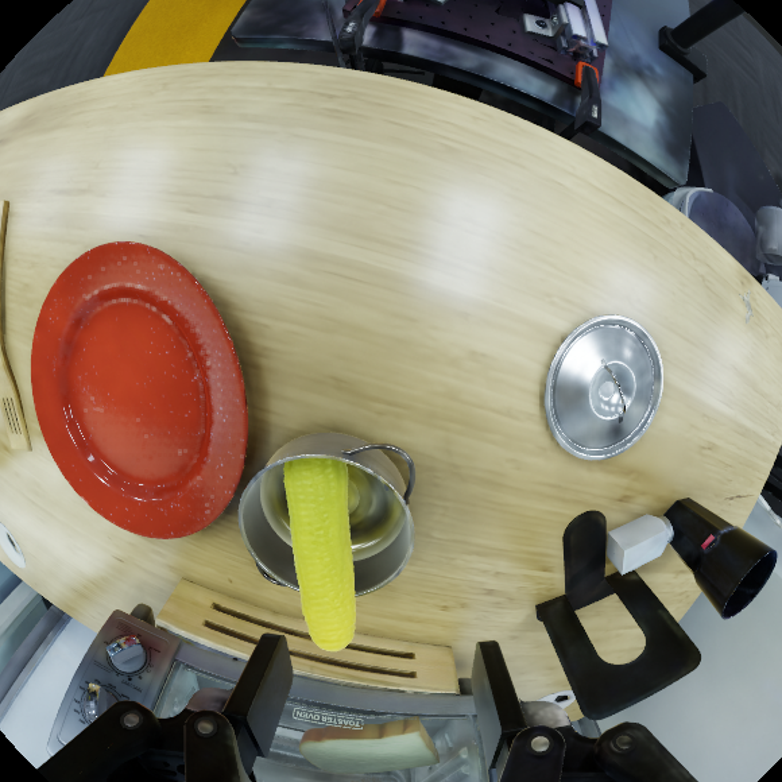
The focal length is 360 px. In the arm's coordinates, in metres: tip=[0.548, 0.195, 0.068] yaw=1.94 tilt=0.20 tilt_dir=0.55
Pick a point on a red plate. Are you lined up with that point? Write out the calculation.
Red plate: pixel (155, 401)
Going straight down, the gripper lands at: (384, 455)
Error right in the image ≈ -0.190 m
Error up in the image ≈ 0.041 m
Image right, in the arm's axes = (cos(yaw), sin(yaw)) = (cos(1.94), sin(1.94)) = (-0.361, 0.933)
Image up, in the arm's axes = (-sin(yaw), cos(yaw)) = (-0.933, -0.361)
Move = error right × image right + error up × image up = -0.190 × (-0.361, 0.933) + 0.041 × (-0.933, -0.361) = (0.030, -0.192) m
Goal = tip + move = (0.548, 0.195) + (0.030, -0.192) = (0.578, 0.003) m
Distance to move = √(0.030² + (-0.192)²) = 0.194 m
Lined up (within 0.02 m)? 0.194 ≥ 0.02, so no
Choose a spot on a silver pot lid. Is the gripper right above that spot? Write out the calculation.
Silver pot lid: pixel (602, 407)
Going straight down, the gripper lands at: (384, 455)
Error right in the image ≈ 0.174 m
Error up in the image ≈ 0.031 m
Image right, in the arm's axes = (cos(yaw), sin(yaw)) = (cos(1.94), sin(1.94)) = (-0.361, 0.933)
Image up, in the arm's axes = (-sin(yaw), cos(yaw)) = (-0.933, -0.361)
Move = error right × image right + error up × image up = 0.174 × (-0.361, 0.933) + 0.031 × (-0.933, -0.361) = (-0.092, 0.151) m
Goal = tip + move = (0.548, 0.195) + (-0.092, 0.151) = (0.456, 0.346) m
Distance to move = √((-0.092)² + 0.151²) = 0.177 m
Lined up (within 0.02 m)? 0.177 ≥ 0.02, so no
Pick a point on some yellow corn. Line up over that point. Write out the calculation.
Yellow corn: pixel (305, 495)
Going straight down, the gripper lands at: (384, 455)
Error right in the image ≈ -0.049 m
Error up in the image ≈ -0.009 m
Image right, in the arm's axes = (cos(yaw), sin(yaw)) = (cos(1.94), sin(1.94)) = (-0.361, 0.933)
Image up, in the arm's axes = (-sin(yaw), cos(yaw)) = (-0.933, -0.361)
Move = error right × image right + error up × image up = -0.049 × (-0.361, 0.933) + (-0.009) × (-0.933, -0.361) = (0.026, -0.042) m
Goal = tip + move = (0.548, 0.195) + (0.026, -0.042) = (0.574, 0.153) m
Distance to move = √(0.026² + (-0.042)²) = 0.049 m
Lined up to begin with (within 0.02 m)? 0.049 ≥ 0.02, so no
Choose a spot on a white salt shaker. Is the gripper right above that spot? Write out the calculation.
White salt shaker: pixel (638, 552)
Going straight down, the gripper lands at: (384, 455)
Error right in the image ≈ 0.236 m
Error up in the image ≈ -0.105 m
Image right, in the arm's axes = (cos(yaw), sin(yaw)) = (cos(1.94), sin(1.94)) = (-0.361, 0.933)
Image up, in the arm's axes = (-sin(yaw), cos(yaw)) = (-0.933, -0.361)
Move = error right × image right + error up × image up = 0.236 × (-0.361, 0.933) + (-0.105) × (-0.933, -0.361) = (0.013, 0.258) m
Goal = tip + move = (0.548, 0.195) + (0.013, 0.258) = (0.561, 0.453) m
Distance to move = √(0.013² + 0.258²) = 0.258 m
Lined up (within 0.02 m)? 0.258 ≥ 0.02, so no
